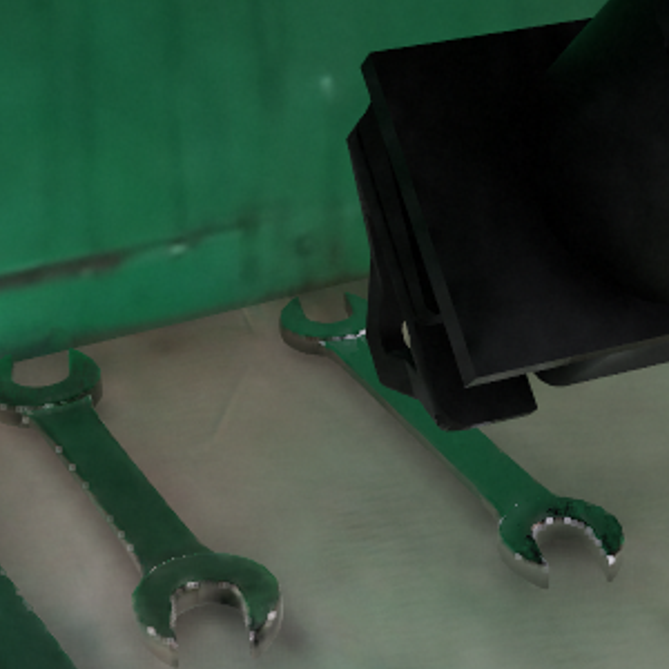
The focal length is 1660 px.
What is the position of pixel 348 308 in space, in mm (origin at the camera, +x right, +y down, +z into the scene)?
(4, -8, 499)

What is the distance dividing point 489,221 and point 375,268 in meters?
0.072

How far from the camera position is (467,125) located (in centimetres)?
31.3

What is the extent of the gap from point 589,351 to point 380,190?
57 mm

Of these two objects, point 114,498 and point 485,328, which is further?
point 114,498

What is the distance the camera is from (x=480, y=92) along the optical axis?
1.037 feet

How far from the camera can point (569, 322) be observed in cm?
30.6

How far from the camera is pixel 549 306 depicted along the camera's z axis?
0.305 m

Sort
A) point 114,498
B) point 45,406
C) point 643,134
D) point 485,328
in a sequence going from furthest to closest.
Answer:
point 45,406 > point 114,498 > point 485,328 > point 643,134

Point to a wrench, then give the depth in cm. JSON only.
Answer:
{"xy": [505, 489], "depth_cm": 40.3}

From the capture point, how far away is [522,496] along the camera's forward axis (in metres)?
0.400

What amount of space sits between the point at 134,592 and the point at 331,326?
0.461 feet

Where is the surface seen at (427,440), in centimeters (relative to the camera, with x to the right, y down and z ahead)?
(2.4, 2.7, 42.6)

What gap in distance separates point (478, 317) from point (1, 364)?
0.670 feet

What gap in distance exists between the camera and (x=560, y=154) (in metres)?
0.300

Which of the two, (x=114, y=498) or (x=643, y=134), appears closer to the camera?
(x=643, y=134)

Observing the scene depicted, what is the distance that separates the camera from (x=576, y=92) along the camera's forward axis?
0.293 meters

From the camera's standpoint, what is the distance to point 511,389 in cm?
33.1
